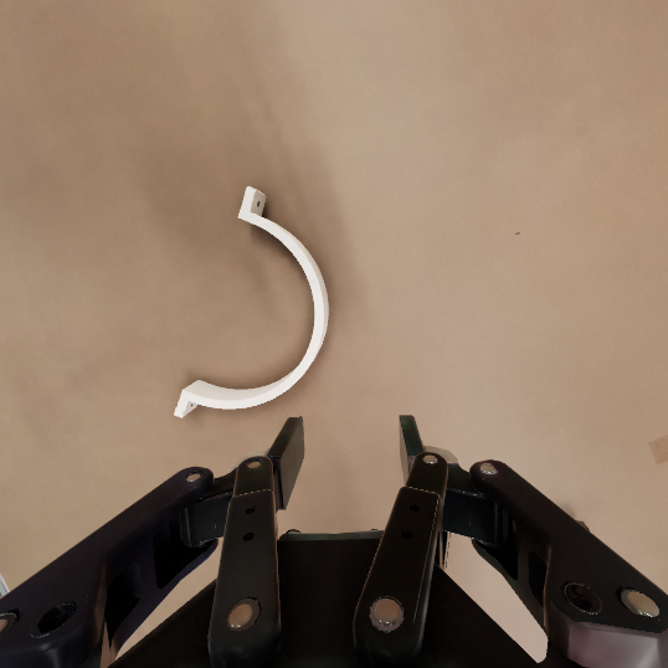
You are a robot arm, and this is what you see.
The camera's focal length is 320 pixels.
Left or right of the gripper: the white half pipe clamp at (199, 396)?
left
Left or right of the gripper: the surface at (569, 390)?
right
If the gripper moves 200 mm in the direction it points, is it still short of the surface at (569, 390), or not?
no
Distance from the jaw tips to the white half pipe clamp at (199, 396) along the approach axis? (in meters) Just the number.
0.098
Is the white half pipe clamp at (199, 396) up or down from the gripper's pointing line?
down
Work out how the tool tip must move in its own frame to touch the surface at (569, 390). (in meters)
right by 0.181, down by 0.020, forward by 0.114
